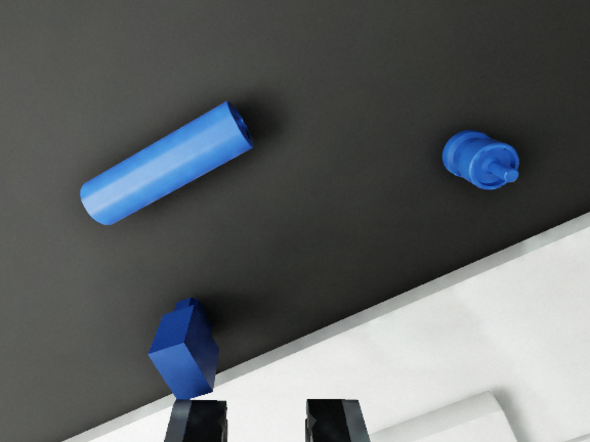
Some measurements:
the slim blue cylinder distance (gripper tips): 78 mm
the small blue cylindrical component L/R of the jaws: right
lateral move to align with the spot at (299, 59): 9 mm right
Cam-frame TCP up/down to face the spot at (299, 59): up
